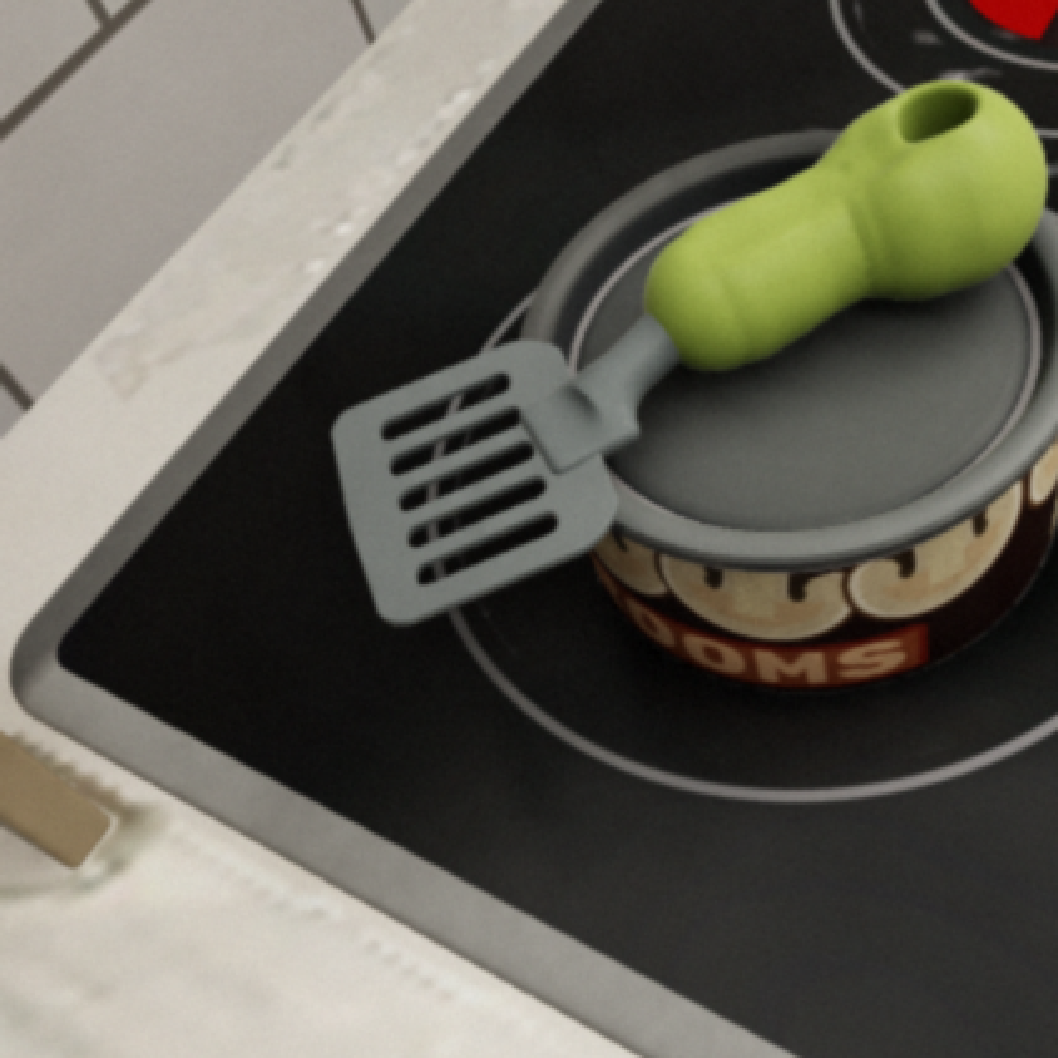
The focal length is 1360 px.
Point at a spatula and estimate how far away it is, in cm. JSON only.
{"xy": [883, 204], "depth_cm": 14.6}
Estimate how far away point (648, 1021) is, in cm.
15.3
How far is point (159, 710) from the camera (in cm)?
18.9
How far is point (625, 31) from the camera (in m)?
0.254
